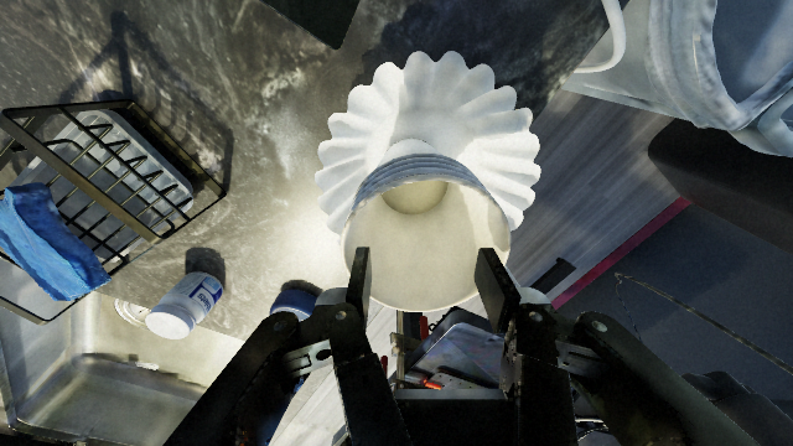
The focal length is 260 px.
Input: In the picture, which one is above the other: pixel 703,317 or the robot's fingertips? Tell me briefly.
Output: In the picture, the robot's fingertips are above pixel 703,317.
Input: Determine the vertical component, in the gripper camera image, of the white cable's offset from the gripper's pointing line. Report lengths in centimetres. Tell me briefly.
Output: Roughly 10.0 cm up.
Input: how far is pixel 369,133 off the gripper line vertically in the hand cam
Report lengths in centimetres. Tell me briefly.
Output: Target offset 3.9 cm up.
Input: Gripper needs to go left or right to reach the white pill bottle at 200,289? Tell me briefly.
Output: I'd say left.
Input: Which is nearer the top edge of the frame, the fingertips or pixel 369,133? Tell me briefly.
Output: Pixel 369,133 is nearer the top of the frame than the fingertips.
